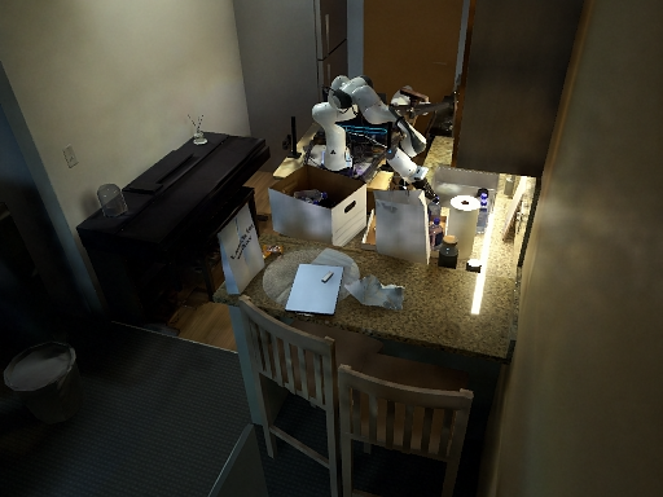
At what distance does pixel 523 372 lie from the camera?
1.415 metres

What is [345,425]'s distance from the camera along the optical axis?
1892mm

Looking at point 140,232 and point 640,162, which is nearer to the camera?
point 640,162

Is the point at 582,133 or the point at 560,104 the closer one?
the point at 582,133

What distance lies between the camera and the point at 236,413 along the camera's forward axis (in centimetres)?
283.1

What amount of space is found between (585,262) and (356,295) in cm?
127.5

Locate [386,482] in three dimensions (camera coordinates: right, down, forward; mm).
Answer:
(265, 1126, 2491)

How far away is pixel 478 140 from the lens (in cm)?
193.1

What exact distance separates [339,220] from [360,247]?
19.5 centimetres

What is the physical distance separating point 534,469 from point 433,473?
5.520ft

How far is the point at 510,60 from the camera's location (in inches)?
68.24

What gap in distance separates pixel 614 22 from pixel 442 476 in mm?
2164

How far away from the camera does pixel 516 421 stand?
1.393 metres

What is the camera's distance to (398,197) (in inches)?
90.90

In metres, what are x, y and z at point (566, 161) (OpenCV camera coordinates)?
(0.594, -0.221, 1.307)

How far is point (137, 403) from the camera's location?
9.540 ft

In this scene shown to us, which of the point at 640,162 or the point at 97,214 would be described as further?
the point at 97,214
